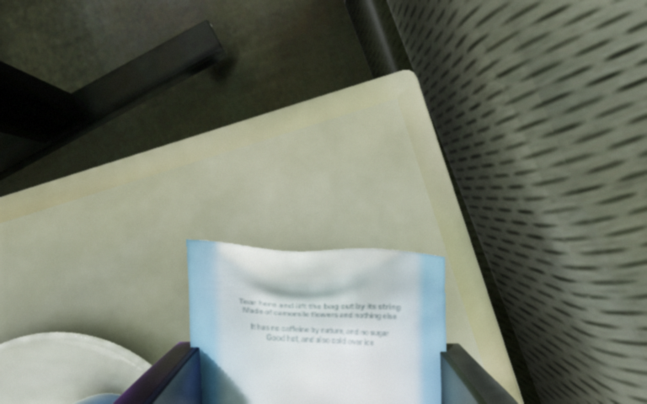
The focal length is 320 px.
Prompt: Depth reading at the surface at 54,241?
Response: The camera is 160 millimetres from the surface at 54,241.

Prompt: Which sits in front relative to the camera, the surface at 467,326 or the surface at 291,314?
Response: Going with the surface at 291,314.

Prompt: Calculate the distance from the surface at 54,241 to the surface at 323,193.
Response: Best guess: 137 millimetres.

